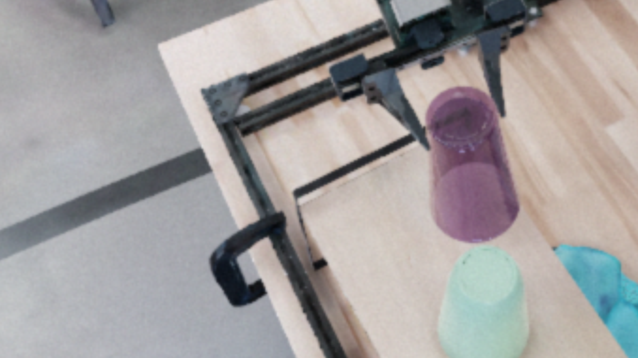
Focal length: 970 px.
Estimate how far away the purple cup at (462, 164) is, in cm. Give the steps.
Physical span ≈ 7.5 cm
Endpoints: (429, 166), (511, 162)
Apparent span = √((511 − 429)² + (166 − 162)²) = 82 px
Depth = focal length × physical span / apparent span = 970 × 7.5 / 82 = 88.7 cm
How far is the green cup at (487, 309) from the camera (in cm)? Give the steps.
Physical span ≈ 7.6 cm
Endpoints: (440, 309), (526, 309)
Apparent span = 526 − 440 = 86 px
Depth = focal length × physical span / apparent span = 970 × 7.6 / 86 = 85.7 cm
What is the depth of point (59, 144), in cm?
215.0
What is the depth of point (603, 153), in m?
1.187
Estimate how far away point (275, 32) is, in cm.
129.9
